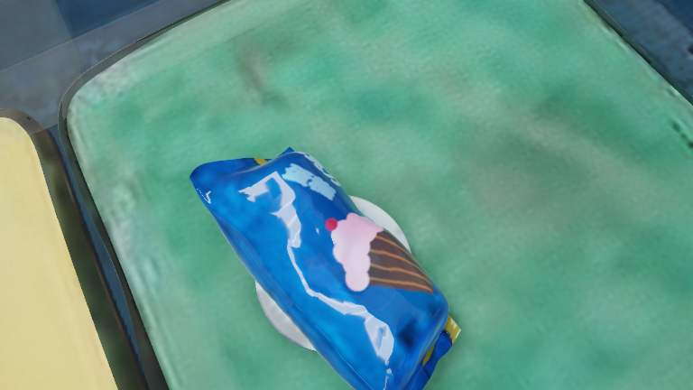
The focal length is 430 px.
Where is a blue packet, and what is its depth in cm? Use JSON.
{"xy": [362, 331], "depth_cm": 13.8}
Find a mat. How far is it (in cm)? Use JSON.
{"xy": [116, 51], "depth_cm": 23.9}
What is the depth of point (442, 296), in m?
0.147
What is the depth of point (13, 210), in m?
0.210
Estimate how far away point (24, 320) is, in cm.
19.1
